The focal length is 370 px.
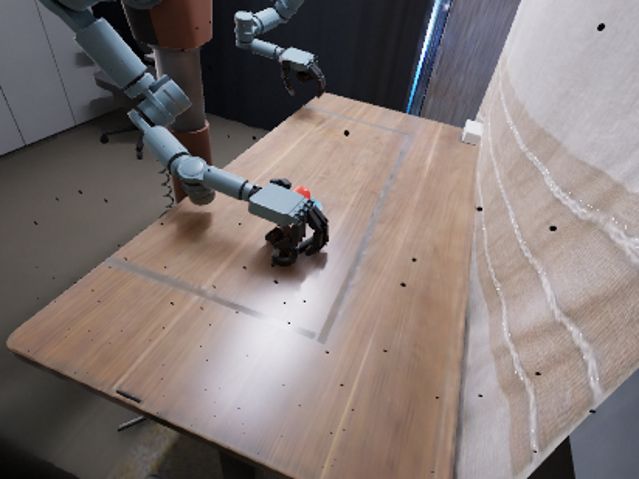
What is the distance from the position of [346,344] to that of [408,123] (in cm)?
114.8

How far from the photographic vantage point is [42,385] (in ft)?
4.770

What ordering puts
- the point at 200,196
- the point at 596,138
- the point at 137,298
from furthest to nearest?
the point at 200,196 → the point at 137,298 → the point at 596,138

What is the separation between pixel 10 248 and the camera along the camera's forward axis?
1961 mm

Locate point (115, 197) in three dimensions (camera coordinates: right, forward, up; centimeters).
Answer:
(-126.0, 237.0, 25.9)

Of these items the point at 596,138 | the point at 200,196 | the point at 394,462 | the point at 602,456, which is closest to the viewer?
the point at 596,138

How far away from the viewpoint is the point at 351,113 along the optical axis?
1556 millimetres

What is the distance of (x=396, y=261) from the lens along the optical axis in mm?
883

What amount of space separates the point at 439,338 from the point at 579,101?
18.57 inches

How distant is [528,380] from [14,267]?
88.13 inches

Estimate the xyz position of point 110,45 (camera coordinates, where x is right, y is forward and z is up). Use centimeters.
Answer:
(-45.5, 83.6, 42.4)

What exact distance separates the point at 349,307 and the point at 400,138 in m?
0.885

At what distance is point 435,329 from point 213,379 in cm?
42.6

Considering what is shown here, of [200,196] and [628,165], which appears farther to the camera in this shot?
[200,196]

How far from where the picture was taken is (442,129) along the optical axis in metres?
1.543

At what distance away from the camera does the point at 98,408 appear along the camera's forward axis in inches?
55.40

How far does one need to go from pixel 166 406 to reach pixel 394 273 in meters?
0.519

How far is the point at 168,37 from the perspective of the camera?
1.086 m

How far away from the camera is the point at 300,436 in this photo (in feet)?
1.842

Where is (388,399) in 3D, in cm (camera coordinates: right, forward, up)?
(11.6, 61.8, -26.7)

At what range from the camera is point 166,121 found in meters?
0.952

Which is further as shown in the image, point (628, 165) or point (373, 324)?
point (373, 324)
